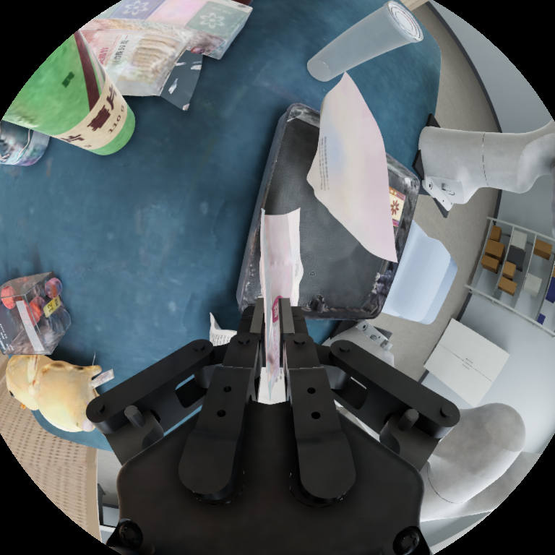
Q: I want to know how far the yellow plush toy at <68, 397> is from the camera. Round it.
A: 16 cm
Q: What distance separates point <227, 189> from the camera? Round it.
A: 25 cm
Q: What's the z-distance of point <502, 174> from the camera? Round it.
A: 20 cm
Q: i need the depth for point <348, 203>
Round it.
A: 16 cm
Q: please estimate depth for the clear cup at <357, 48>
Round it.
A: 13 cm
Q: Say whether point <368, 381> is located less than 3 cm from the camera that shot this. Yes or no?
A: No
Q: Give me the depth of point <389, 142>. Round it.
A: 30 cm
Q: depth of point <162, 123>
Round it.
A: 18 cm
